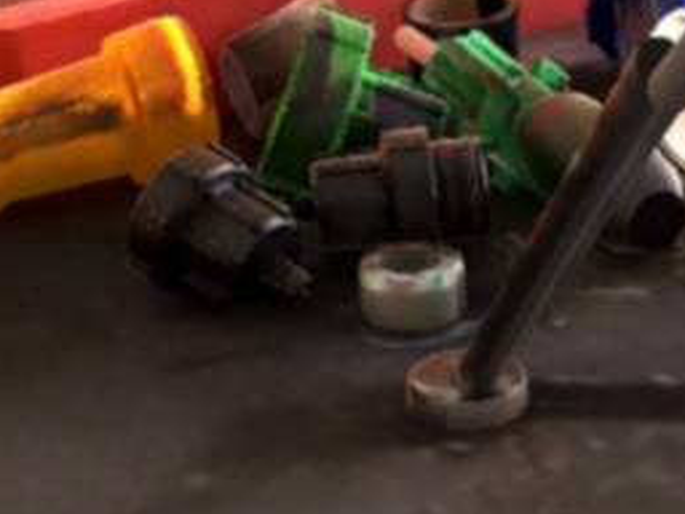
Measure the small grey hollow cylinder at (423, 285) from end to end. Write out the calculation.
True size ≈ 3.1 cm
Edge pixels: (359, 285), (465, 285)
Size in the image = 465 - 359 = 106 px
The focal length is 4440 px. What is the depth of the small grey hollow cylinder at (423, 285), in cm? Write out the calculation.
Distance = focal length × true size / size in the image = 4440 × 3.1 / 106 = 129.8 cm
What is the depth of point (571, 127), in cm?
136.3
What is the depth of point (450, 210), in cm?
134.0
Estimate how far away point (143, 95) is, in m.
1.396
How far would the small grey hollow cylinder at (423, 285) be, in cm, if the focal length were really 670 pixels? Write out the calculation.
Distance = focal length × true size / size in the image = 670 × 3.1 / 106 = 19.6 cm
